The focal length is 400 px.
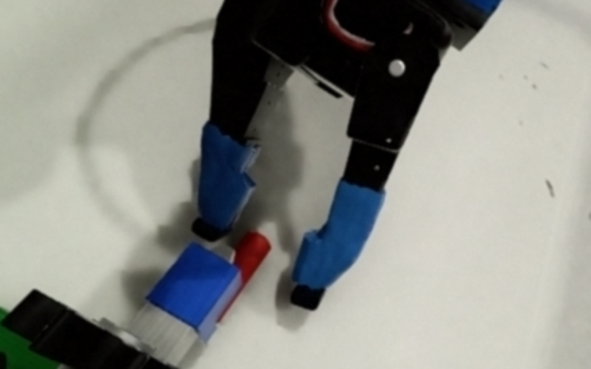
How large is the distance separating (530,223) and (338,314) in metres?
0.12

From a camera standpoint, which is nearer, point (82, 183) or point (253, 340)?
point (253, 340)

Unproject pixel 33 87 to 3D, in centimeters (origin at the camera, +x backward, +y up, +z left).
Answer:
(-19.3, 3.7, 10.5)

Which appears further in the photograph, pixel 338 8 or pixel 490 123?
pixel 490 123

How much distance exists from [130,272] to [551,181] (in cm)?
22.7

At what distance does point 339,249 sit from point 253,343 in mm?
55

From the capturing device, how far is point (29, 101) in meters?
0.19

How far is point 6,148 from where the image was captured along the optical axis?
7.05 inches

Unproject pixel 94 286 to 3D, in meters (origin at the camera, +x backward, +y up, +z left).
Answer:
(-0.159, -0.040, 0.073)

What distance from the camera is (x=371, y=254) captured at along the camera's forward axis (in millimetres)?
181

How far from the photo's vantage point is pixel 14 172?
175 mm

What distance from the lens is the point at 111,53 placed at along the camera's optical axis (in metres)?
0.21

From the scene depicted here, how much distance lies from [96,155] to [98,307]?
0.06m

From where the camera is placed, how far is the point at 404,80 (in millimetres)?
114

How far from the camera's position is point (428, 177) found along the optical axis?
0.679ft

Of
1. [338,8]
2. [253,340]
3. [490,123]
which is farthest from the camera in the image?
[490,123]

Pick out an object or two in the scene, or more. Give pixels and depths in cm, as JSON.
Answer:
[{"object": "crank", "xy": [191, 289], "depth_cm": 11.9}]

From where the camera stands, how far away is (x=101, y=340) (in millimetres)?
79
